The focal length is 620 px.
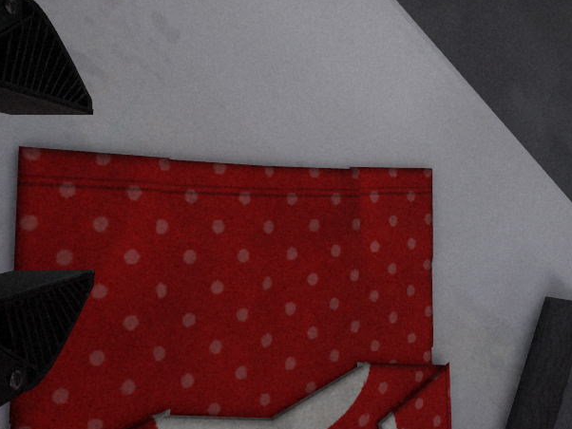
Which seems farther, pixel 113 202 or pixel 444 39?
pixel 444 39

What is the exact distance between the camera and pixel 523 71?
5.605ft

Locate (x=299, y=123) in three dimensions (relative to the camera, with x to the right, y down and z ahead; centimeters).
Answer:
(0.9, -6.1, 41.2)

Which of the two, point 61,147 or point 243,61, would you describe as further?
point 243,61

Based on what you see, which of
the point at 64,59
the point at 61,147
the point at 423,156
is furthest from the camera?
the point at 423,156

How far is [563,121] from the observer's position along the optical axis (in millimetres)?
1816

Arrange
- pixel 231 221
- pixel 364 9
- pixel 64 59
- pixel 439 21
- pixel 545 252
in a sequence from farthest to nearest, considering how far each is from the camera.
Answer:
pixel 439 21 > pixel 545 252 > pixel 364 9 > pixel 231 221 > pixel 64 59

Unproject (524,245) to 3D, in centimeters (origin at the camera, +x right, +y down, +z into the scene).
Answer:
(21.2, 2.7, 54.4)

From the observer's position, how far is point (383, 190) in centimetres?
44.6

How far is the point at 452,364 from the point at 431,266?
8.7cm

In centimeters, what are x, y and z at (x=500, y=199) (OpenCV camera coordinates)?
(18.3, -1.3, 52.4)

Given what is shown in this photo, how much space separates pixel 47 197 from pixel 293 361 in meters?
0.19

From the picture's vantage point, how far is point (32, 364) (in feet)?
0.51

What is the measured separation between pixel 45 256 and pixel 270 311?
0.14m

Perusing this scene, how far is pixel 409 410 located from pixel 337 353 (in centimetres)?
7.7

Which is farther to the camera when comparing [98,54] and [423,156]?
[423,156]

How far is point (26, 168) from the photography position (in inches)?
12.48

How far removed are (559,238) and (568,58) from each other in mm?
1470

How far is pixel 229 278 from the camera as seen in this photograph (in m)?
0.38

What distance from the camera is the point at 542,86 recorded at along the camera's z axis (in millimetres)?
1756

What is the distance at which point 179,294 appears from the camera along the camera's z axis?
36.3cm

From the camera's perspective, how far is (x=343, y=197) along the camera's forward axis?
427mm

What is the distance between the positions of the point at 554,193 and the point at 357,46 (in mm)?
256
